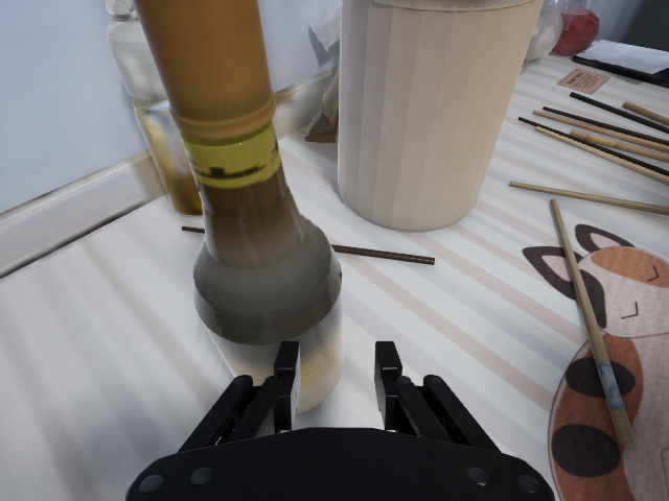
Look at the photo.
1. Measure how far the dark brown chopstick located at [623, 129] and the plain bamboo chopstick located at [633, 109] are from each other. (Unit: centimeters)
6.8
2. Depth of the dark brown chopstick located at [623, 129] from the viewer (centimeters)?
47.5
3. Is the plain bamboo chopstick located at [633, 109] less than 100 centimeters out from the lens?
yep
